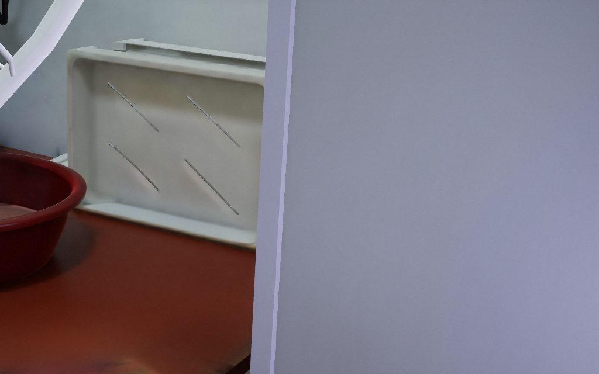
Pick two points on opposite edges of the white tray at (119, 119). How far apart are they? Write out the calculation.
Physical size ≈ 30.0 cm
Opposite edges: (150, 228), (175, 59)
Apparent size = sqrt((175 - 150)^2 + (228 - 59)^2) = 171 px
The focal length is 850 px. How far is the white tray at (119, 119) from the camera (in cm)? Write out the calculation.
Depth = focal length * physical size / apparent size = 850 * 30.0 / 171 = 149.1 cm
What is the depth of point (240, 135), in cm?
139.0
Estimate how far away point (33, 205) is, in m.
1.408
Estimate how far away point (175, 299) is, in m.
1.200
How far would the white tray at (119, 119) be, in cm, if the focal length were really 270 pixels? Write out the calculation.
Depth = focal length * physical size / apparent size = 270 * 30.0 / 171 = 47.4 cm
